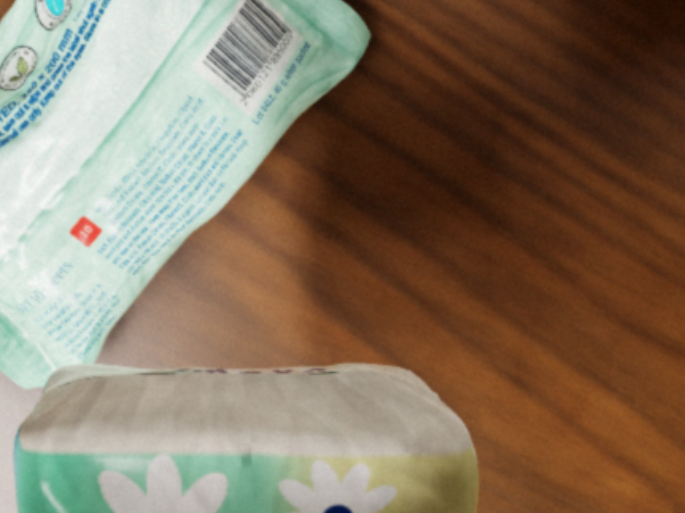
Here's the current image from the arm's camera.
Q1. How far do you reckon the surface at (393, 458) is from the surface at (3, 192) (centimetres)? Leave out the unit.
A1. 11.6

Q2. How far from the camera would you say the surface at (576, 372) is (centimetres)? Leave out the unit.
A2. 21.4

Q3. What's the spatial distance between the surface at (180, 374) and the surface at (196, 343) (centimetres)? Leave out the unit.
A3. 11.9

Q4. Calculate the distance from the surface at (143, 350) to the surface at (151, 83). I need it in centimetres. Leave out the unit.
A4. 7.9

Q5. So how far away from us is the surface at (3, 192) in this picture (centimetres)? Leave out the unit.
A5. 15.1

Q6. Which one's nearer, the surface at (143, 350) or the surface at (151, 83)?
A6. surface at (151, 83)

